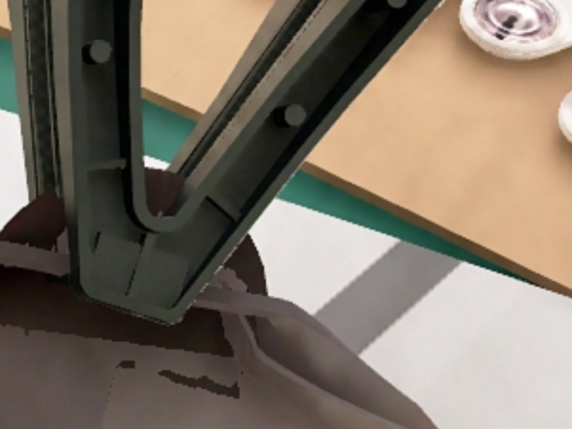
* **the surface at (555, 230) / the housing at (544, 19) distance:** 5cm
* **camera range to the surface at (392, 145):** 63cm
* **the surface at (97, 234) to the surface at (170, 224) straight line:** 1cm
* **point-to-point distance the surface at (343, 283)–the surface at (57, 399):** 18cm
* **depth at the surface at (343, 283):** 61cm
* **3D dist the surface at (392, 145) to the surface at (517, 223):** 3cm
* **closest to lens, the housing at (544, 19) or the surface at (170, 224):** The surface at (170, 224)
